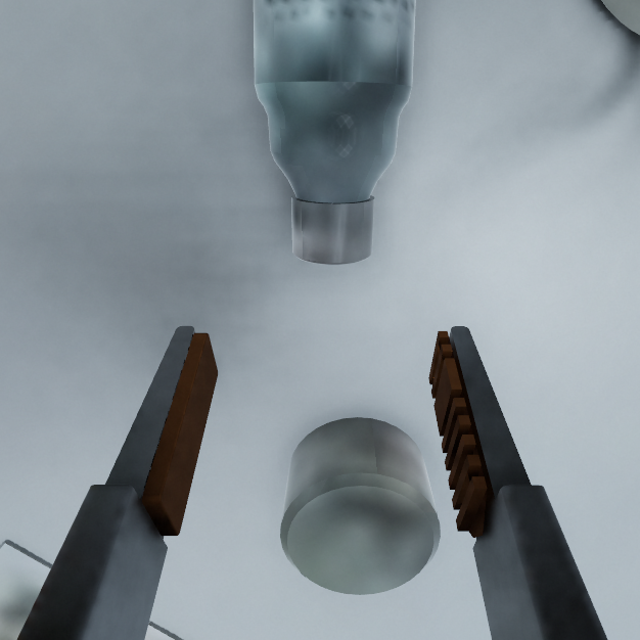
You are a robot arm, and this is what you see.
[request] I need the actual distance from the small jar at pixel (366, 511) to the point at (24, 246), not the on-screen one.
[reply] 158 mm.
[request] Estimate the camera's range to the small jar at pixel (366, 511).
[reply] 171 mm.
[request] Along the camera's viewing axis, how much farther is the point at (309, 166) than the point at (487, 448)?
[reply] 46 mm.
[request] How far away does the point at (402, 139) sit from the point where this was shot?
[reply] 157 mm.
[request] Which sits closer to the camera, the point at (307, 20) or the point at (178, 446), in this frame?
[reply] The point at (178, 446).
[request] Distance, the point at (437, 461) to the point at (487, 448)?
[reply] 137 mm.
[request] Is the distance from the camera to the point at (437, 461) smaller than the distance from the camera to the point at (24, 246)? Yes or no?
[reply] No.
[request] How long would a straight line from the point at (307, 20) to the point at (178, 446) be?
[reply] 99 mm.
